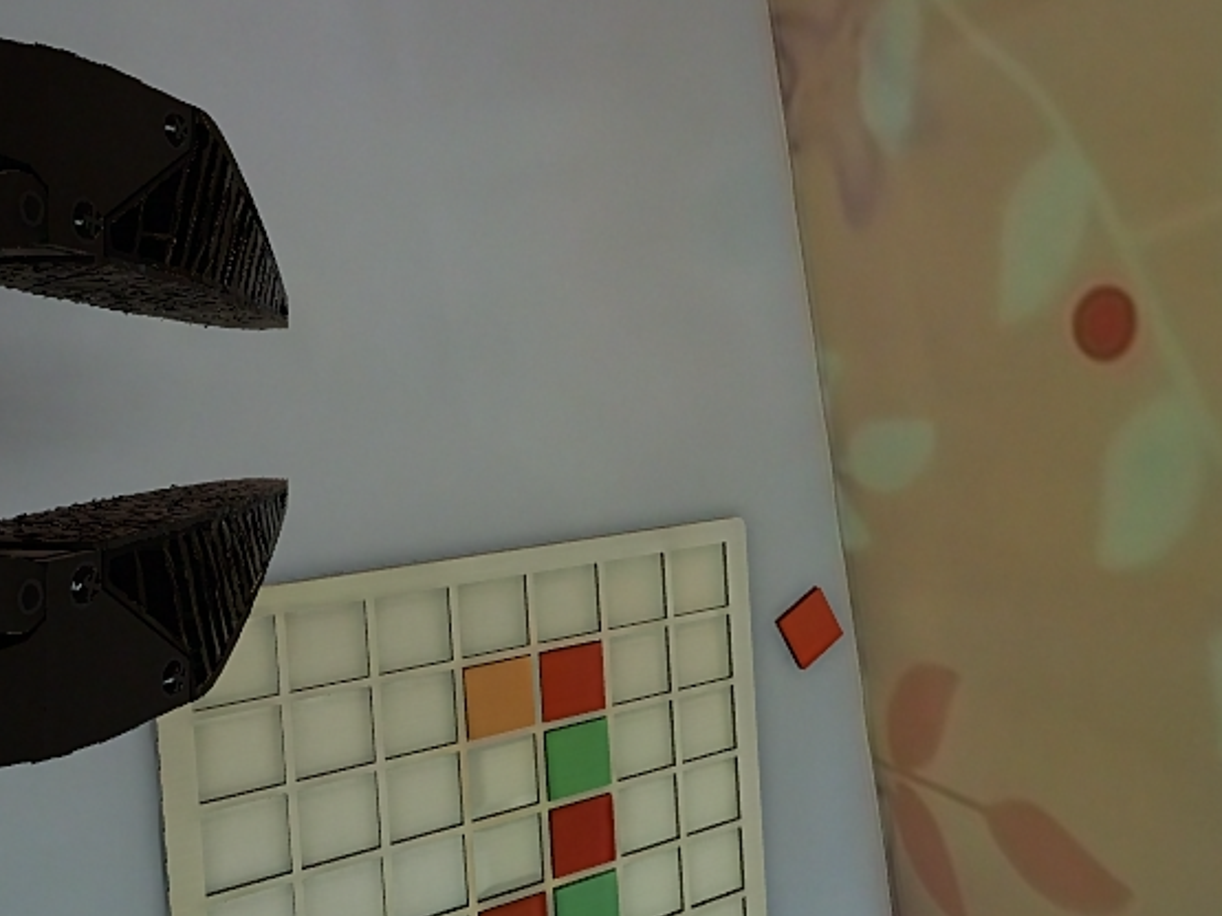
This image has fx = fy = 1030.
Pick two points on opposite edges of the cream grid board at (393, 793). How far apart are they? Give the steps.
Real span ~ 22.1 cm
Edge pixels: (163, 806), (759, 773)
Span in the image = sqrt((759 - 163)**2 + (806 - 773)**2) = 597 px
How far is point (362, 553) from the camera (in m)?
0.35
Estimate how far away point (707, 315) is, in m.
0.42
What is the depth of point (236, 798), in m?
0.33
